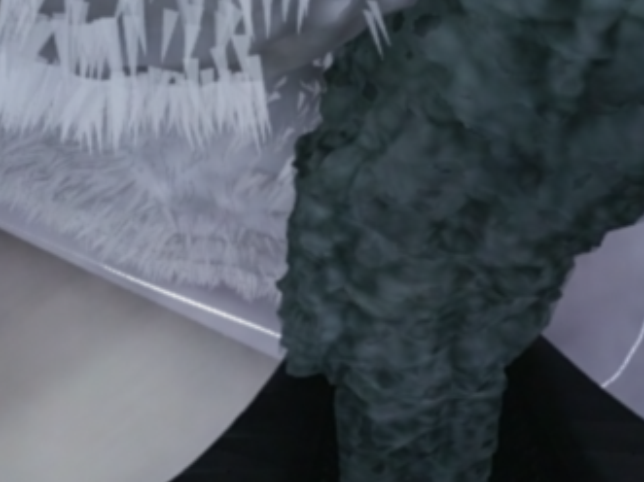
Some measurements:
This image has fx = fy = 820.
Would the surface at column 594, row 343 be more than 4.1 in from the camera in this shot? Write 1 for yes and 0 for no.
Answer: 1
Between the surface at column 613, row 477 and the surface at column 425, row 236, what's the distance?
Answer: 1.1 in
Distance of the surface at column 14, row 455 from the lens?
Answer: 8.0 in
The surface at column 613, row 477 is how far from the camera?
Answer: 2.9 in
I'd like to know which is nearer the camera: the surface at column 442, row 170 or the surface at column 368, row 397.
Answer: The surface at column 442, row 170
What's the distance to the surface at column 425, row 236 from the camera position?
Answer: 3.3 in
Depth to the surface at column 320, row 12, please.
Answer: 2.2 in
